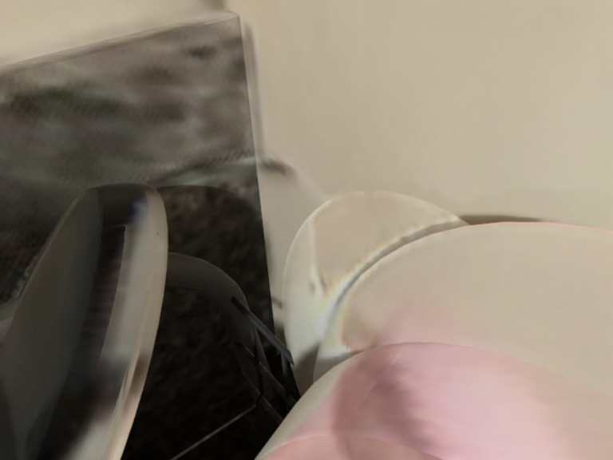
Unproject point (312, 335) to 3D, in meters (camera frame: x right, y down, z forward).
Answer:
(0.003, 0.046, 0.240)

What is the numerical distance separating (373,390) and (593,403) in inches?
1.85

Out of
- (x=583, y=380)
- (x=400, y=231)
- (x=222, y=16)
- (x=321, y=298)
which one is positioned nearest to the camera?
(x=583, y=380)

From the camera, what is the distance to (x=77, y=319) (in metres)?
0.144

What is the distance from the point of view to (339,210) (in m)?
0.216

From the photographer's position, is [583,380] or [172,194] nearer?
[583,380]

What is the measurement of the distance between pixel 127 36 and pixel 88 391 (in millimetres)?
157

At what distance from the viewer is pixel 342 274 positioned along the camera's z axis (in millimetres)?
211

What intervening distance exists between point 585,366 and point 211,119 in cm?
20.2

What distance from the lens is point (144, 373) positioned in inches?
5.34

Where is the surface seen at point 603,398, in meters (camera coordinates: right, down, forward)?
(0.058, 0.033, 0.108)

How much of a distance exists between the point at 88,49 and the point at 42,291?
96 mm

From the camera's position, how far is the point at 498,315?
127 millimetres

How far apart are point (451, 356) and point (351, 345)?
4.5cm

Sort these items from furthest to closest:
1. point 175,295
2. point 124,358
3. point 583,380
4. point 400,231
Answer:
point 175,295 → point 400,231 → point 124,358 → point 583,380

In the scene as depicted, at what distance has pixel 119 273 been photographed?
0.480ft

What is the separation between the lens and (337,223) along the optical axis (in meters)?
0.216

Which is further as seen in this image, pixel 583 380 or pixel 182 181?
pixel 182 181

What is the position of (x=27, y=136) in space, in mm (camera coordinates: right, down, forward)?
(-110, -37, 218)

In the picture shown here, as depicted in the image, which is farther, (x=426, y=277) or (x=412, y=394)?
(x=426, y=277)

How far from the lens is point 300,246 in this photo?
0.243 metres

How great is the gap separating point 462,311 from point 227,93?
174mm

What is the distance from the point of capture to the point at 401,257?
0.159 meters
